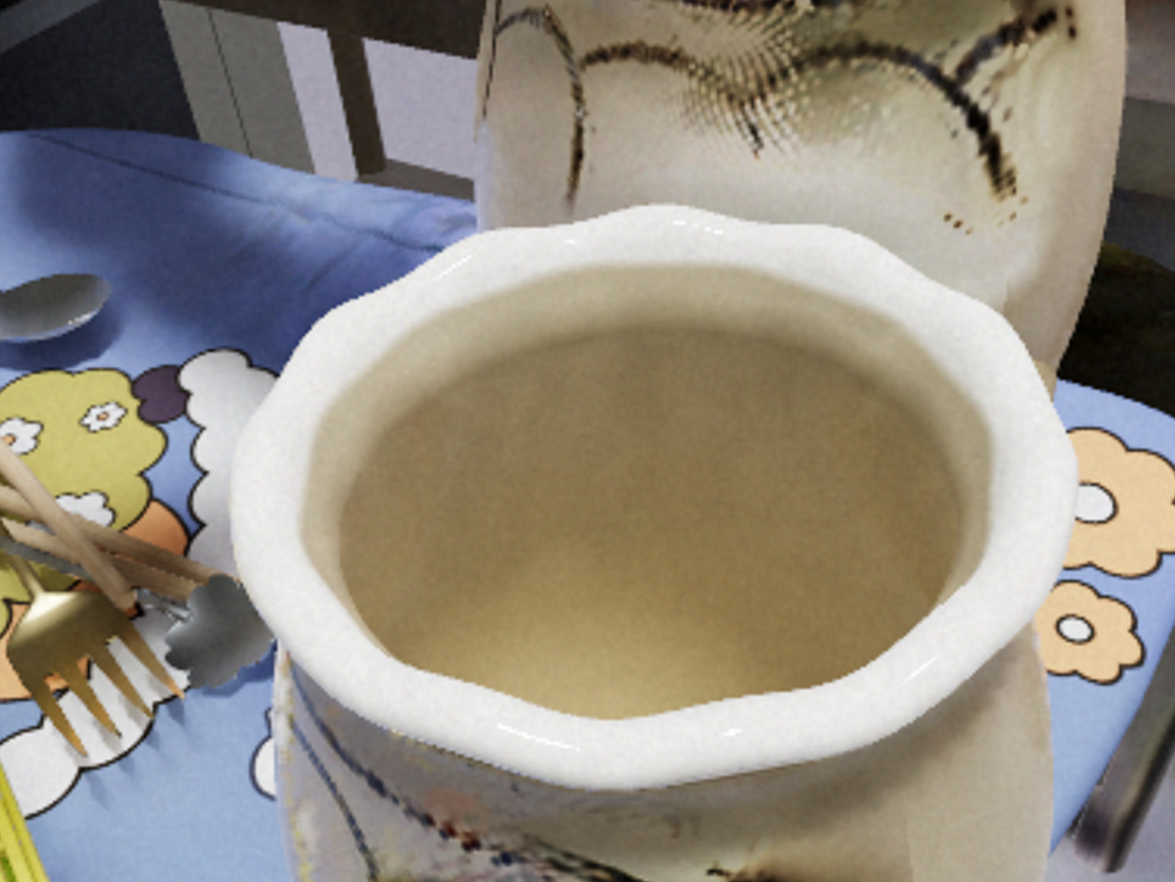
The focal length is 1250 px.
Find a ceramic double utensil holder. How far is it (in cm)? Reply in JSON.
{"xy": [631, 422], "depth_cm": 16.1}
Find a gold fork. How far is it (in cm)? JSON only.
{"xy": [76, 615], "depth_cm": 27.8}
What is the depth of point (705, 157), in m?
0.14
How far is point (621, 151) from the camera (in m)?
0.15
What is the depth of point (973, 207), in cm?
14.7
